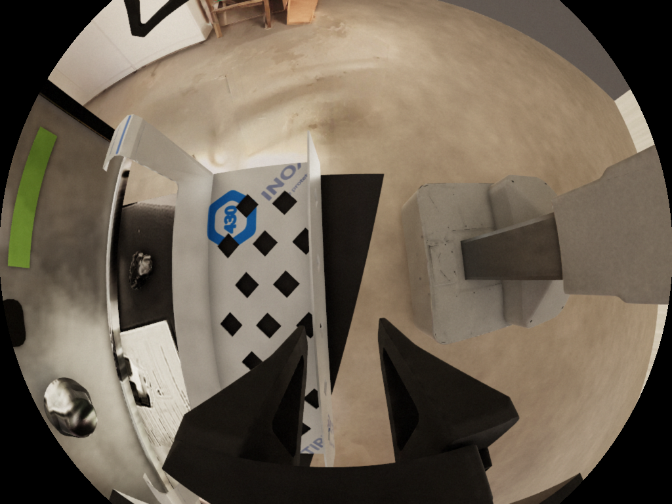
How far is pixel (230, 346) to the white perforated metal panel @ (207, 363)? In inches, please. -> 0.9 inches
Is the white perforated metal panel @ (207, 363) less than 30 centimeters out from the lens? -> yes
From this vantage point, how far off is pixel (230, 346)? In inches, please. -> 5.8 inches
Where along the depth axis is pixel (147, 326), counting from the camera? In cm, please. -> 15.1 centimeters
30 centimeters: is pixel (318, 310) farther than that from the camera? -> no
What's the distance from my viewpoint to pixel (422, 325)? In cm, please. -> 70.1 centimeters
